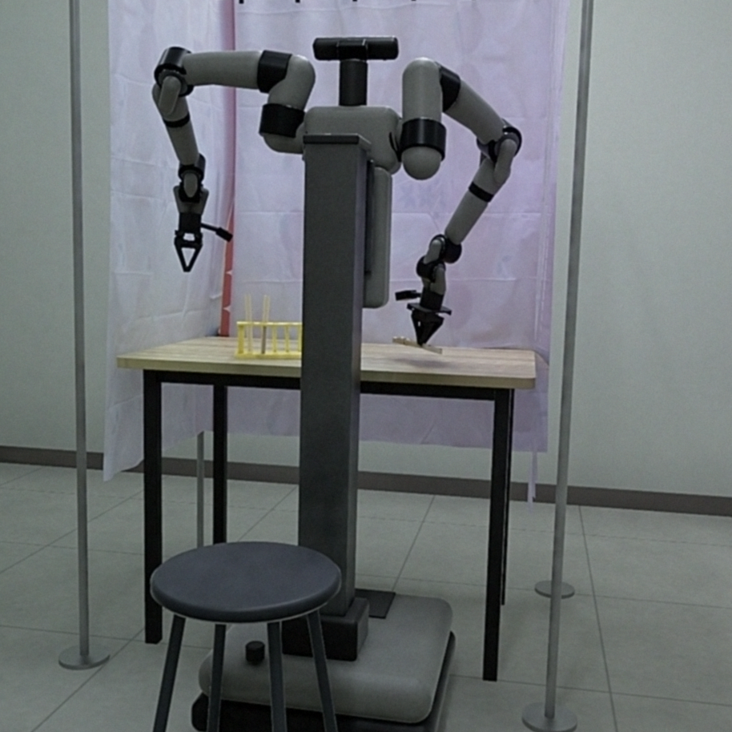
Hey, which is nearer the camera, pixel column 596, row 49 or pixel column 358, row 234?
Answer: Closer: pixel column 358, row 234
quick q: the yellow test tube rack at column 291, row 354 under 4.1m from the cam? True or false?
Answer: True.
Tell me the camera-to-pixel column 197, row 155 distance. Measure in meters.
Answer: Somewhere near 2.06m.
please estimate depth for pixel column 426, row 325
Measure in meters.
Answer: Looks like 2.11m.
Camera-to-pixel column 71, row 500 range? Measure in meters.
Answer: Roughly 3.47m from the viewpoint.
